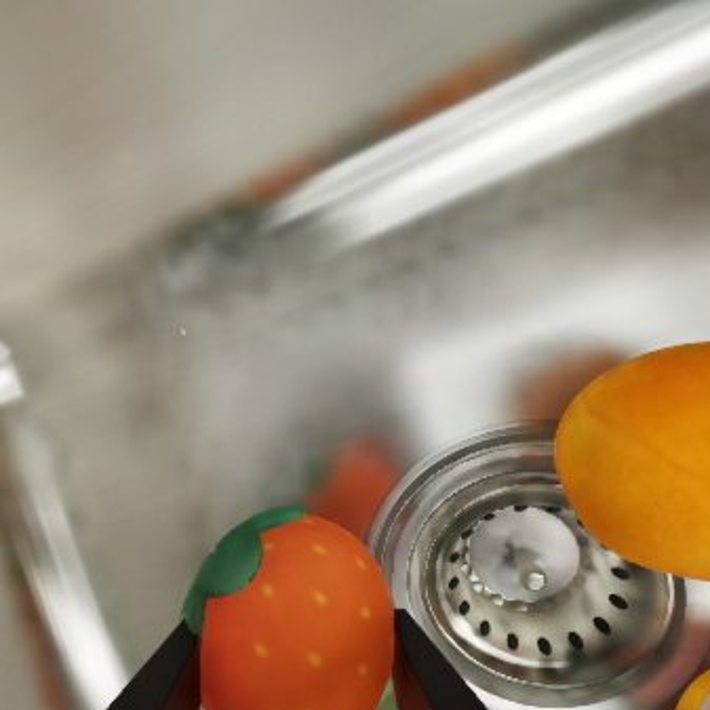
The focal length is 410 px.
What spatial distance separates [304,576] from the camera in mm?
82

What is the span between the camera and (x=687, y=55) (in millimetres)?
143

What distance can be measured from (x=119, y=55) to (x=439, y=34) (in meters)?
0.078

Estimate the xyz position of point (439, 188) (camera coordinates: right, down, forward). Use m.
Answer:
(0.023, -0.049, 0.149)

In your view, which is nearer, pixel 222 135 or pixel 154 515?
pixel 222 135

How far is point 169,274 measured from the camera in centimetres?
15.3

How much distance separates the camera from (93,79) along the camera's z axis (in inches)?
3.53

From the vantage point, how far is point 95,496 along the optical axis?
0.513 ft

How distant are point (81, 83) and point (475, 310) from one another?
12.0cm

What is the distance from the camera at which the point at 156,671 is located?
0.222 feet

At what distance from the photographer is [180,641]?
7.6 centimetres

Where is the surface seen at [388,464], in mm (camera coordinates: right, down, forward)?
(9, 44, 147)

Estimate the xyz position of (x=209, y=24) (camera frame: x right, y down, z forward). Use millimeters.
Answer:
(-32, -63, 92)

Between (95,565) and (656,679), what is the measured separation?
0.218 m

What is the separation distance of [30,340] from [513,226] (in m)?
0.189

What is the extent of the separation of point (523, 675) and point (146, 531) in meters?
0.160

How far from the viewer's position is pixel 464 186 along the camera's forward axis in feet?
0.489

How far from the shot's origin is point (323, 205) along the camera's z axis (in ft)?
0.489

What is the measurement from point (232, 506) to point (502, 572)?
117 mm
